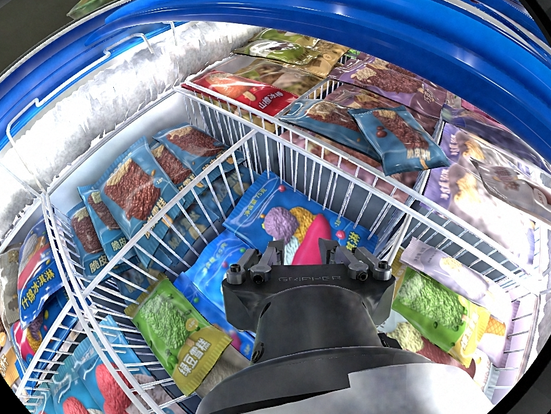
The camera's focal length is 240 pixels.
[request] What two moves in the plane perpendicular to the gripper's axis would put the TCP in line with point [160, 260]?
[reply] 17.3 cm to the left; 4.2 cm down
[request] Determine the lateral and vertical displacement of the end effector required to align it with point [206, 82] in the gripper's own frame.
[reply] 14.2 cm to the left; 20.7 cm up
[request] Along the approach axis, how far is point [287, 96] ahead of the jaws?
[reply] 10.0 cm
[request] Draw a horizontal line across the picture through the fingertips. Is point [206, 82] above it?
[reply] yes
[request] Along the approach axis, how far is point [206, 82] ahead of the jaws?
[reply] 11.7 cm
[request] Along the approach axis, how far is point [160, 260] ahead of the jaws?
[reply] 2.2 cm
